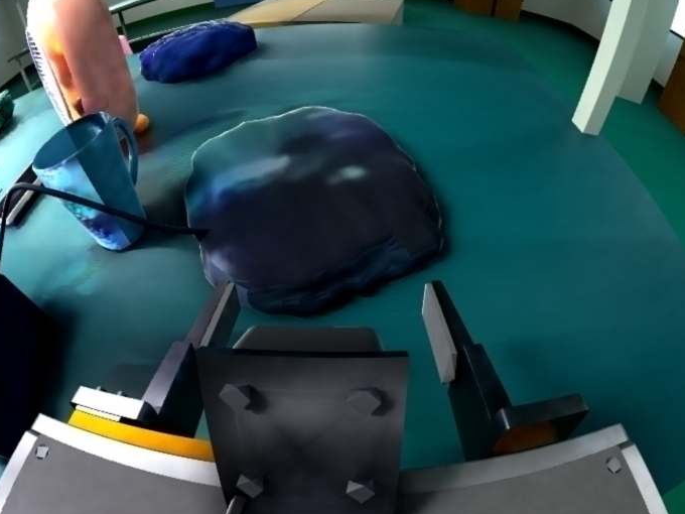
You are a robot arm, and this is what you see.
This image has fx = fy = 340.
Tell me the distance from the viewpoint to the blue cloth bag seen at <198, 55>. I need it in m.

0.517 meters

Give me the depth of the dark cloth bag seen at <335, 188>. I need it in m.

0.280 meters

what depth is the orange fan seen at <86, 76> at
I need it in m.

0.267 meters

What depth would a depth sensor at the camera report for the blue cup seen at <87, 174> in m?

0.210 meters

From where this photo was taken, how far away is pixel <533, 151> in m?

0.391 meters

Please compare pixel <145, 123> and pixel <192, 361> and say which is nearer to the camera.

Pixel <192, 361>

